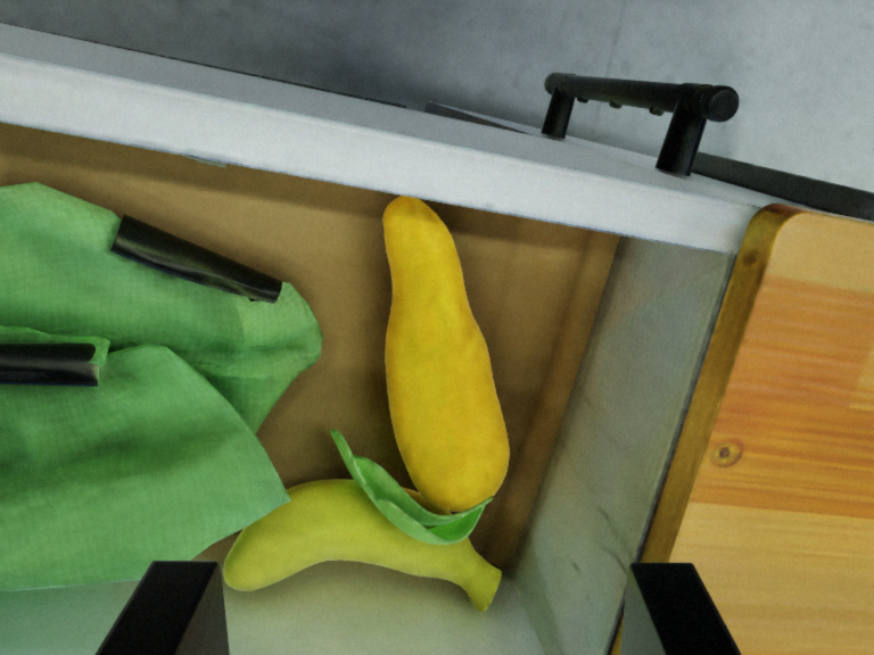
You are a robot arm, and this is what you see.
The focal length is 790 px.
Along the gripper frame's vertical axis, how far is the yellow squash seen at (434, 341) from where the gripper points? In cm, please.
1.4 cm down
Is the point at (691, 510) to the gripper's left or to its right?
Right
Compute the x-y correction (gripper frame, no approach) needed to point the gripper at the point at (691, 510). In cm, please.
6.6 cm to the right, then 4.6 cm down
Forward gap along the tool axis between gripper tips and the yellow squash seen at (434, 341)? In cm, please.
13.9 cm
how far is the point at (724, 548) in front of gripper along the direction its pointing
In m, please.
0.104 m
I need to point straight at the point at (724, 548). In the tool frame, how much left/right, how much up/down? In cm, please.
7.7 cm to the right, then 5.9 cm down
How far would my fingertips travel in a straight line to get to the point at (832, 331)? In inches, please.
5.7 in
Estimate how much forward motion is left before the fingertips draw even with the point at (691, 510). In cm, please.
10.1 cm
